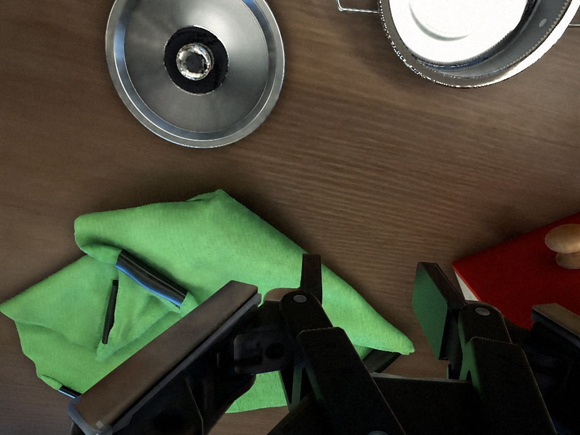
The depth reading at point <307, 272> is 14.5 centimeters.
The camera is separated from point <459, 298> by 13.2 centimeters.
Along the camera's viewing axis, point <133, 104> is 22.9 centimeters out.
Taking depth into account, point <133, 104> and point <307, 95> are 10.0 centimeters apart.
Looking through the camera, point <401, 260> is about 28.2 centimeters away.
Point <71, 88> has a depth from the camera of 22.9 centimeters.
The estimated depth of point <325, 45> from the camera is 22.3 centimeters.
